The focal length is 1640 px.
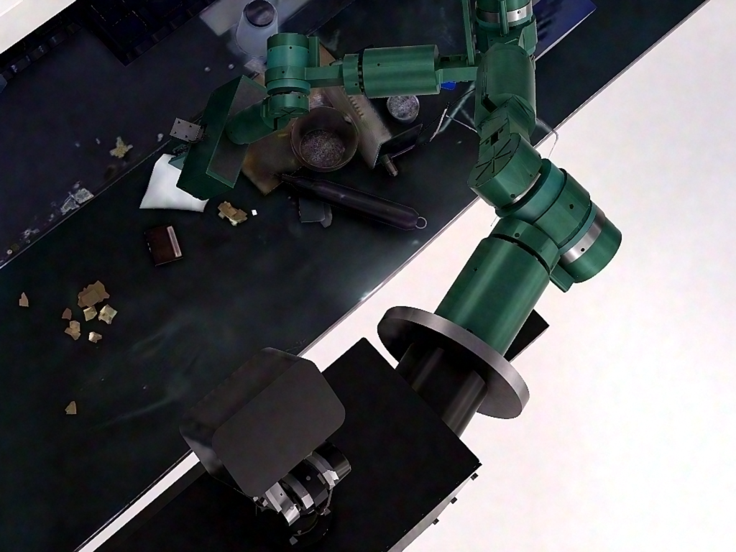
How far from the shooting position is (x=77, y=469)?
215.7 cm

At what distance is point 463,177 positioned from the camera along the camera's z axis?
237.2 cm

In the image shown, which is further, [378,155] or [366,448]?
[378,155]

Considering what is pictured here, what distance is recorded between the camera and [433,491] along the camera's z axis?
1485 mm

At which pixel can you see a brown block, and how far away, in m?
[161, 243], 2.271 m

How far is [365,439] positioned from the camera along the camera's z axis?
4.898 ft

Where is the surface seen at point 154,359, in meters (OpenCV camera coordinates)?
(-0.290, 0.112, 2.221)

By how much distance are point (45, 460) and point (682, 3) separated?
1180 millimetres

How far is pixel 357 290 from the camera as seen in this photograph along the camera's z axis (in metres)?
2.29

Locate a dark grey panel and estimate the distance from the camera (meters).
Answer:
(310, 213), 2.318 meters

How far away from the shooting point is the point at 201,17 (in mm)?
2376

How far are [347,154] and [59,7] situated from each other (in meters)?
0.51

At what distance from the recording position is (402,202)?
2347 mm

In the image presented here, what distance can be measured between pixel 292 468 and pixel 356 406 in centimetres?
16.9

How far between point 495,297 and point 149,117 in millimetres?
859

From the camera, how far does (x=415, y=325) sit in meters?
1.57

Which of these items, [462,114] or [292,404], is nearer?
[292,404]

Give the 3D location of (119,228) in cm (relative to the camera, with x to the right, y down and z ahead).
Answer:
(-34.5, -6.5, 227.8)

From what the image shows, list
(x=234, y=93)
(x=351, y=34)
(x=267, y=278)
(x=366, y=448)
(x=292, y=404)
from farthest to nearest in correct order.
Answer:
(x=351, y=34), (x=267, y=278), (x=234, y=93), (x=366, y=448), (x=292, y=404)
